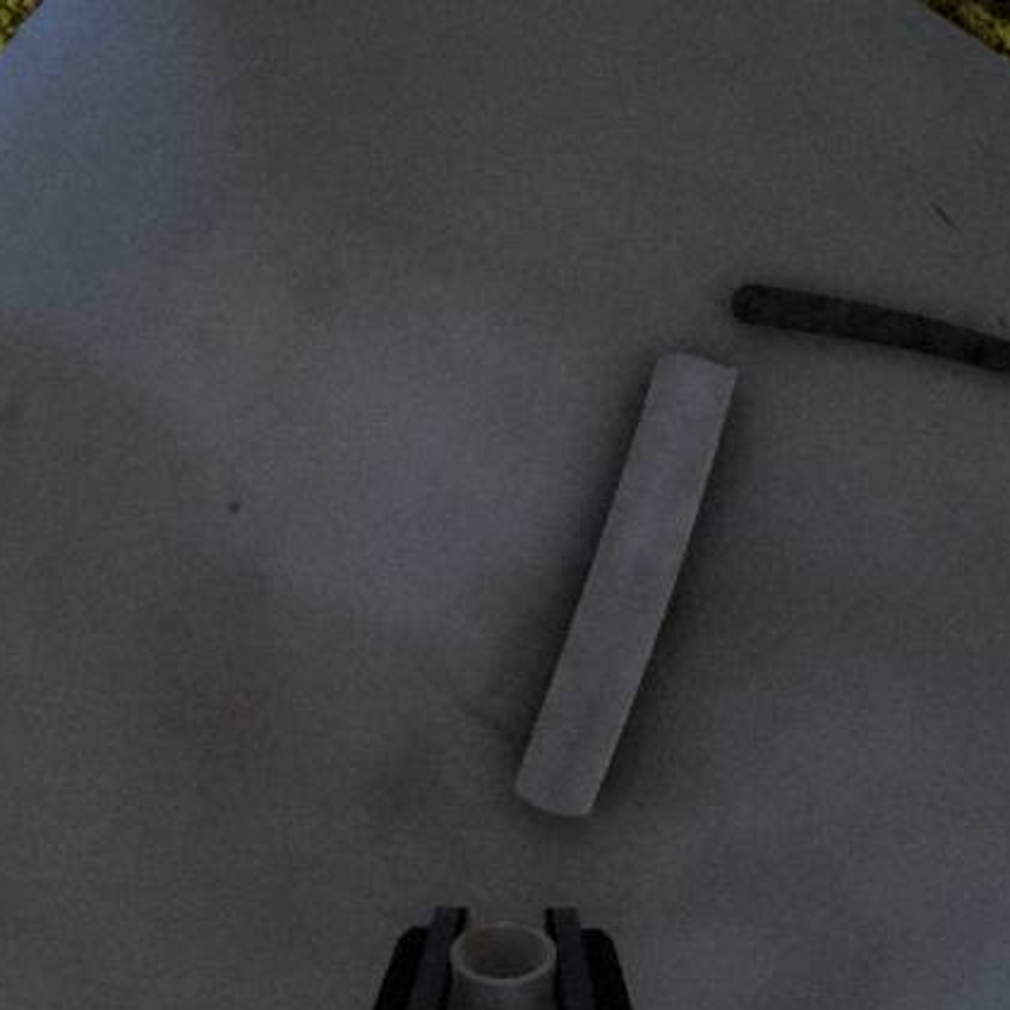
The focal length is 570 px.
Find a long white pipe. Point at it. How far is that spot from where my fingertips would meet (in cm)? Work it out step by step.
Where the fingertips would meet: pixel (506, 958), depth ≈ 10.2 cm
Long white pipe: pixel (692, 387), depth ≈ 11.8 cm
Forward = object depth - fingertip depth = 11.8 - 10.2 = 1.6 cm
Right of the fingertips ≈ 4.1 cm
Down from the fingertips ≈ -12.3 cm
Total distance = sqrt(forward^2 + right^2 + down^2) = sqrt(1.6^2 + 4.1^2 + (-12.3)^2) = 13.1 cm
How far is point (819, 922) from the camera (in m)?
0.138
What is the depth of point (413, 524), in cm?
14.0
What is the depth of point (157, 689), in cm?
14.2
